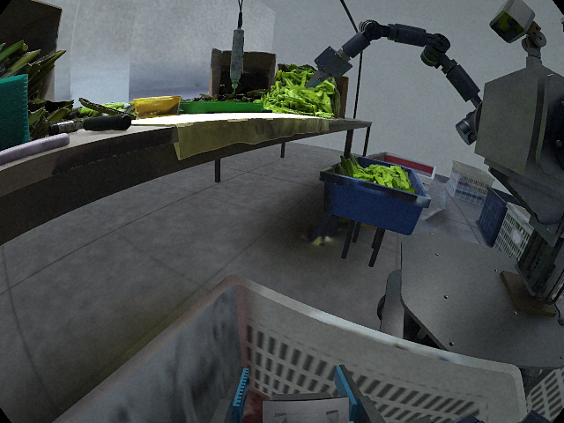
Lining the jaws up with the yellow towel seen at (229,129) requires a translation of 88 millimeters left and 271 millimeters up.
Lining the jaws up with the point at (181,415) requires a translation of 209 millimeters left and 262 millimeters down.
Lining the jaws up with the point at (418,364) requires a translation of 217 millimeters right and 112 millimeters down.
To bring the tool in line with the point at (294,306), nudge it right.
